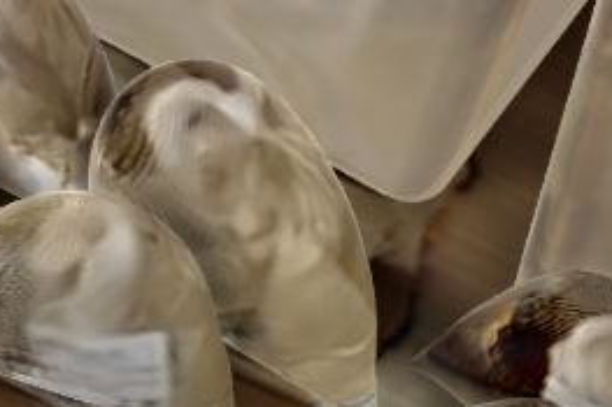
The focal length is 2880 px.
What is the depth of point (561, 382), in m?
0.759
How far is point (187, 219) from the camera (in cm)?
75.3
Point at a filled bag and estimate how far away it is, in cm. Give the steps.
Pixel: (308, 308)
Edge pixels: (130, 82), (374, 355)
Apparent size = sqrt((374 - 130)**2 + (355 - 82)**2) = 366 px
Real size ~ 9.8 cm
Distance = focal length * real size / apparent size = 2880 * 9.8 / 366 = 77.1 cm
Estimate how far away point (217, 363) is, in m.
0.761
